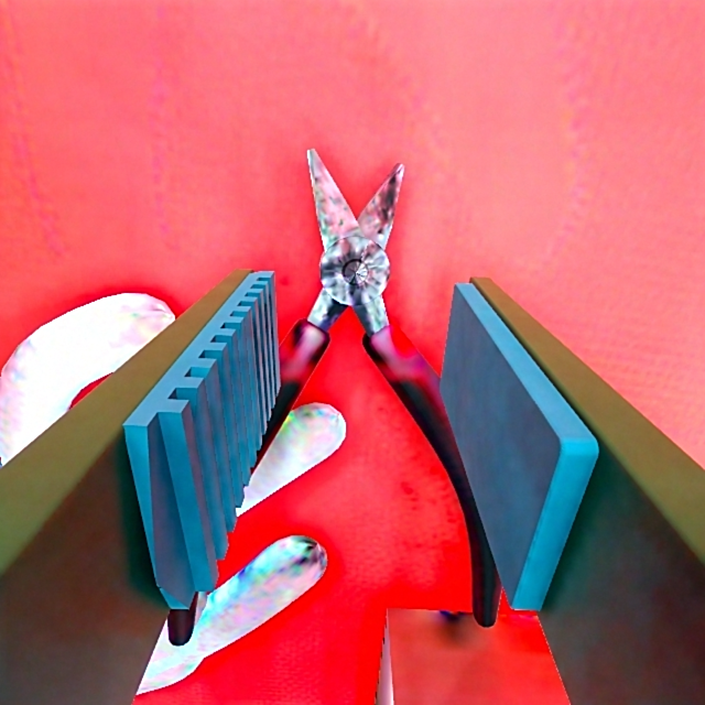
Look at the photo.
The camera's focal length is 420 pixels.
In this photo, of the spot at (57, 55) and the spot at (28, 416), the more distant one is the spot at (28, 416).
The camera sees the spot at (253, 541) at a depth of 13.8 cm.
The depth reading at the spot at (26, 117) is 9.1 cm.
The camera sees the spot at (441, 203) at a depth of 9.7 cm.
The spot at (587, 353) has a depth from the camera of 11.1 cm.
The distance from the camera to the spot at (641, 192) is 9.5 cm.
